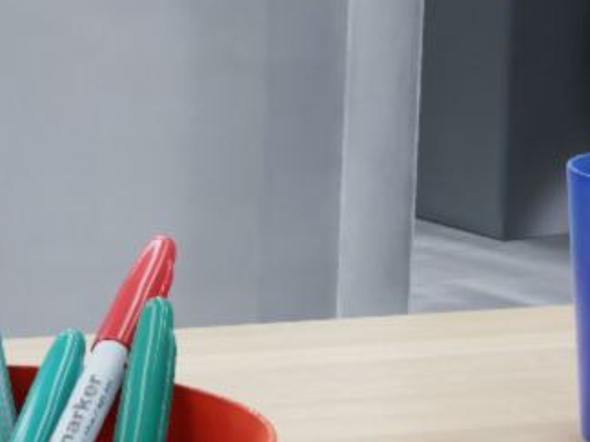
farther object (point x=26, y=22 | point x=308, y=413)	point x=26, y=22
proximity winner point x=341, y=37 vs point x=170, y=421	point x=170, y=421
point x=399, y=210 range from camera	2.37 meters
range point x=308, y=413 to point x=341, y=37	1.05 meters
